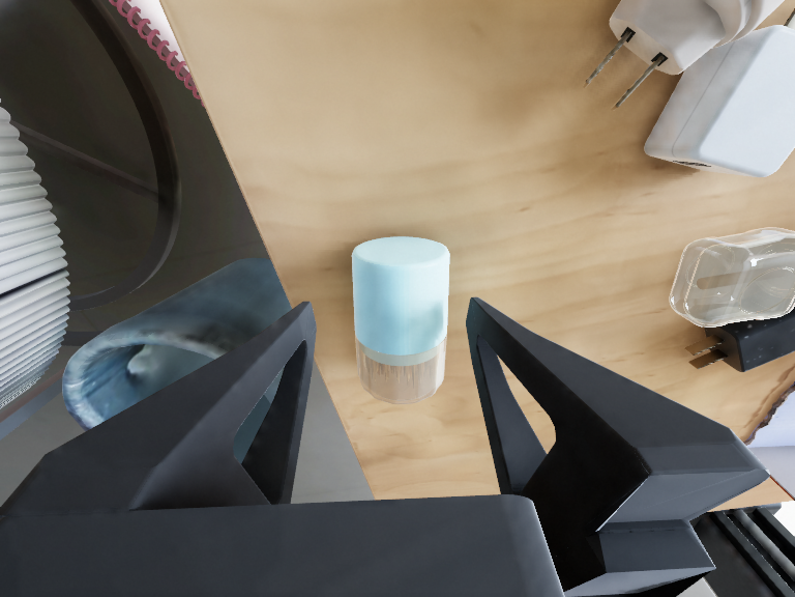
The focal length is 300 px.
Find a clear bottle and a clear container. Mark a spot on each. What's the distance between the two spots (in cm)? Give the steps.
Clear bottle: pixel (761, 261), depth ~ 12.5 cm
Clear container: pixel (395, 268), depth ~ 10.7 cm
Gap in the image plane ~ 15.2 cm
Depth gap = 12.5 - 10.7 = 1.8 cm
Straight-line distance = sqrt(gap in the image plane**2 + depth gap**2) = sqrt(15.2**2 + 1.8**2) = 15.3 cm
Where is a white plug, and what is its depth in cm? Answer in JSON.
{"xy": [693, 35], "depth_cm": 8.6}
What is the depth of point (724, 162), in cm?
10.6
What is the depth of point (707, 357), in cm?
17.1
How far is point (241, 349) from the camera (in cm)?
7.4
